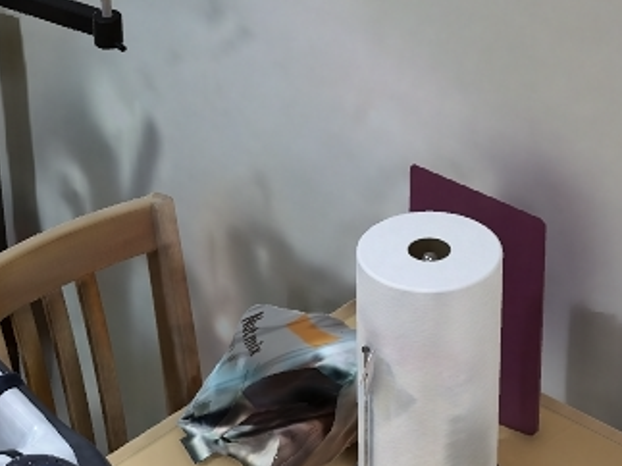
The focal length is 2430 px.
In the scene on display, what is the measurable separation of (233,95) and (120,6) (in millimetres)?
203

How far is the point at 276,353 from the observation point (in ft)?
8.26

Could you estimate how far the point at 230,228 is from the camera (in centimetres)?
303.7

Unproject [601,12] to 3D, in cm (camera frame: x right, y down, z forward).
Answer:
(29.1, -22.0, 244.4)

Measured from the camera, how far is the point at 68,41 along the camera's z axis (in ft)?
10.22

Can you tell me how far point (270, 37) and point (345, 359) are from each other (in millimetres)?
502

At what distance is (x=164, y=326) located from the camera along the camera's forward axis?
9.349 ft

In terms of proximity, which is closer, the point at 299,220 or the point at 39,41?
the point at 299,220

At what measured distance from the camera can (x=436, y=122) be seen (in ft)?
8.81

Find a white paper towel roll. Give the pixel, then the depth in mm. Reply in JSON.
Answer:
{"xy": [420, 374], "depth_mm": 2343}

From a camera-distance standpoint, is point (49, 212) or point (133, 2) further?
point (49, 212)

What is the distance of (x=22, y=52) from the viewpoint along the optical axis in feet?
10.50

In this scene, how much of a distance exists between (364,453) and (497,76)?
44.1 cm

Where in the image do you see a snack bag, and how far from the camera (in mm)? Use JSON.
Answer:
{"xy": [285, 351], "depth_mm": 2510}

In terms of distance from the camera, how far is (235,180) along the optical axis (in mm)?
2987

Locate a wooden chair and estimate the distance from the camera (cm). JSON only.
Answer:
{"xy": [37, 258], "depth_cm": 269.3}

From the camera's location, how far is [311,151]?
2.86 m

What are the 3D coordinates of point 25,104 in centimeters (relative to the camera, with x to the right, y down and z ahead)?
(-38.1, -17.1, 324.6)

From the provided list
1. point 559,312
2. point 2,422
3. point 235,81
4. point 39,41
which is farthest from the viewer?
point 39,41

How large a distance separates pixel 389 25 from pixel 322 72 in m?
0.14
